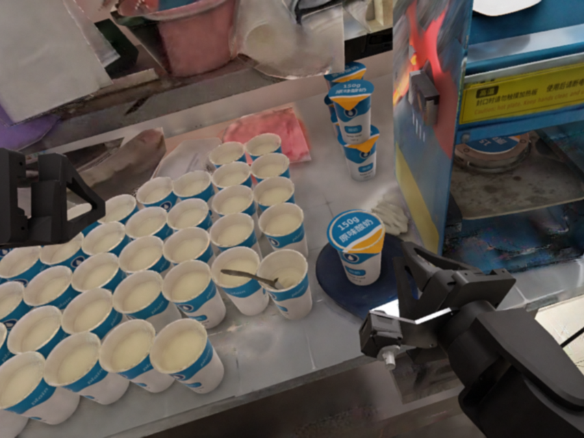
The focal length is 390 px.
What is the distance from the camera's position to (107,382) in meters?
0.52

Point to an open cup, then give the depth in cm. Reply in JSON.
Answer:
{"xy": [79, 363], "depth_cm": 51.4}

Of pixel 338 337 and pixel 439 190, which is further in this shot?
pixel 338 337

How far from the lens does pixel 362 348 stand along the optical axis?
29.1cm

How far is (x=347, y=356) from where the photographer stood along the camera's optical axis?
1.680ft

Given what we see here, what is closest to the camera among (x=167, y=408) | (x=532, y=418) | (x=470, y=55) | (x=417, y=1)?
(x=532, y=418)

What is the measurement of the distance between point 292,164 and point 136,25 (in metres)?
0.37

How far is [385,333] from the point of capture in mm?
282

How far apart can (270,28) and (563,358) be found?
1.892 feet

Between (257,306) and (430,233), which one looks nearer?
(430,233)

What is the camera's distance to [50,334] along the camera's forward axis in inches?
22.02

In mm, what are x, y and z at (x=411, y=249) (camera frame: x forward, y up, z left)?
(386, -31, -121)

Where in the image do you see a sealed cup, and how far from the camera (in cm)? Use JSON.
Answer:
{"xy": [361, 157], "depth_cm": 69.6}

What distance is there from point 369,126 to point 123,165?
48.2 centimetres

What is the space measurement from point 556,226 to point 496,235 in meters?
0.09

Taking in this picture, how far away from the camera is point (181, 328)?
1.668 ft

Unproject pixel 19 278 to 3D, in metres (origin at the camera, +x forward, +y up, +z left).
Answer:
(0.644, -0.096, 0.433)

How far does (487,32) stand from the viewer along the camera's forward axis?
1.188 ft

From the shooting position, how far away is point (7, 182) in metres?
0.27
